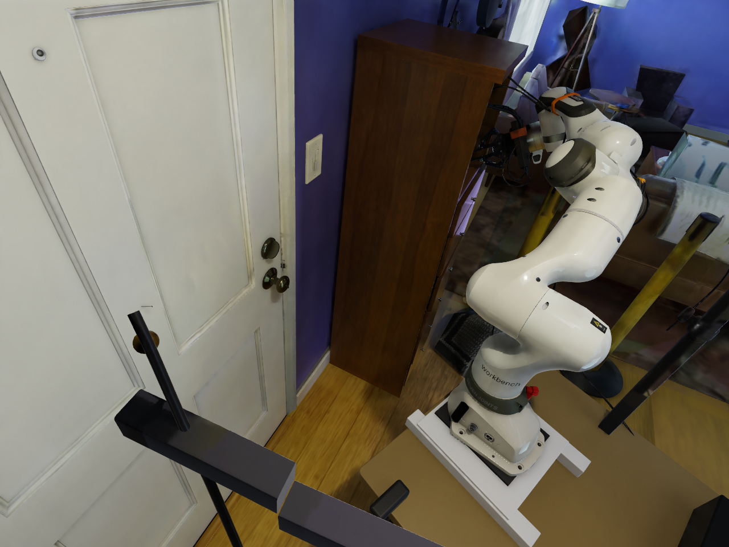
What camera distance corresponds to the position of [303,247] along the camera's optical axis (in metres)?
1.31

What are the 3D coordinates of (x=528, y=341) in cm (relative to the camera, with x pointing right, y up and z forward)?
(28.2, -11.7, 69.0)

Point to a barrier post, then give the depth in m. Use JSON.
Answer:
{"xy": [600, 376], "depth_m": 2.144}

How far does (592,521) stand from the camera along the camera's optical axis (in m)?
0.83

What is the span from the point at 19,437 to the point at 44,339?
17.2cm

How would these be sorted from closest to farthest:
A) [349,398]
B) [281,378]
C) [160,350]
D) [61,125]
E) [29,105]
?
[29,105], [61,125], [160,350], [281,378], [349,398]

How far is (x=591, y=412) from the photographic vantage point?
102.7 centimetres

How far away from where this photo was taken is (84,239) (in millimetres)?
605

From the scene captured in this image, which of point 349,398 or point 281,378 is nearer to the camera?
point 281,378

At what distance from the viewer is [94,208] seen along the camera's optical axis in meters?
0.60

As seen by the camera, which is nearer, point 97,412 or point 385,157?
point 97,412

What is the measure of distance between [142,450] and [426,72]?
46.41 inches

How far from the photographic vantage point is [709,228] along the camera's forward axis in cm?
156.8

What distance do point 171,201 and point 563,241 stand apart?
0.71 meters

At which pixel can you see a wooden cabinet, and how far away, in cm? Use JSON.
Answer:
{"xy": [399, 213], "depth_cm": 134.5}

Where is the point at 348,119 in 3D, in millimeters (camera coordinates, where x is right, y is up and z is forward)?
(-49, 485, 1264)

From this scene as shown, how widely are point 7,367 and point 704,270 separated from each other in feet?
9.99

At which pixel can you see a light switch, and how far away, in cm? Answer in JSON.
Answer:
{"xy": [314, 145], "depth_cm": 110.9}

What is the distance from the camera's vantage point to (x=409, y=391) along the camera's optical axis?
199.1 cm

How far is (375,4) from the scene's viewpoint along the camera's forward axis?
114.4 centimetres
